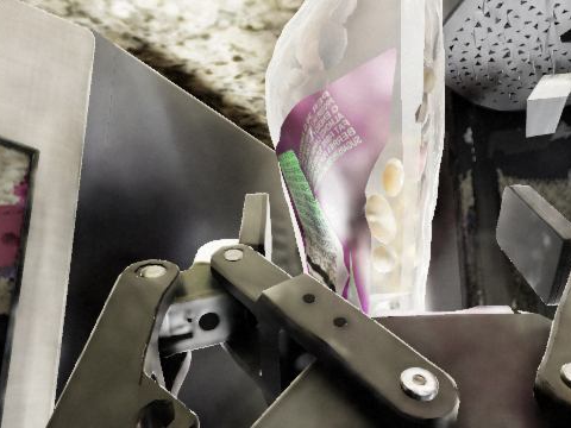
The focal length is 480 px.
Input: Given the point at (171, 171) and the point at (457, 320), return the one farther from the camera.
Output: The point at (171, 171)
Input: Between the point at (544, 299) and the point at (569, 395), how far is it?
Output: Roughly 7.1 cm
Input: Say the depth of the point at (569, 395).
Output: Roughly 7.1 cm
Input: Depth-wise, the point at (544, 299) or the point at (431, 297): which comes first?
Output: The point at (544, 299)
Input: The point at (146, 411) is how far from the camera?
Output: Roughly 7.8 cm
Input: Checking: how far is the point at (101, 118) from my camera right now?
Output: Roughly 20.6 cm
